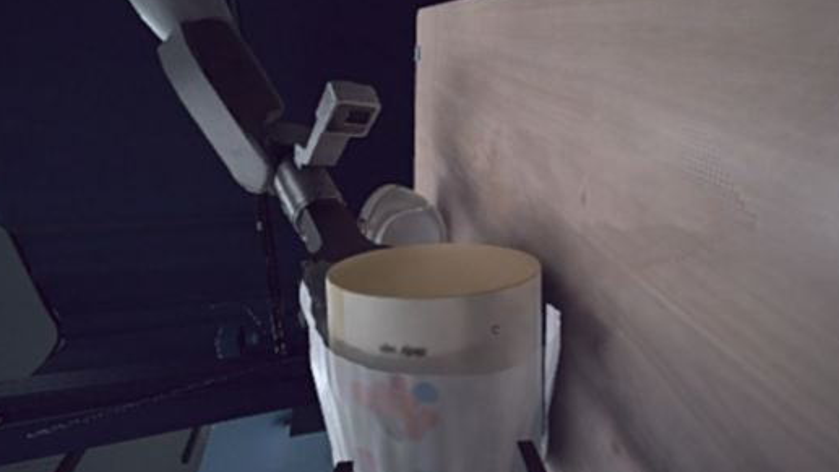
What left/right and up/down correction puts point column 499, row 359 dead ahead of the jaws?
Right: 0.032m and up: 0.037m
For the tool to point directly at point column 575, row 68, does it move up or down in the camera picture?
Up
Current distance from fingertips to point column 546, row 292?
0.113m
How far forward is point column 499, row 359, measured from the fingertips along where the gripper points?
0.023m
how far is point column 575, row 68 in front of gripper along the direction its pointing
0.037m
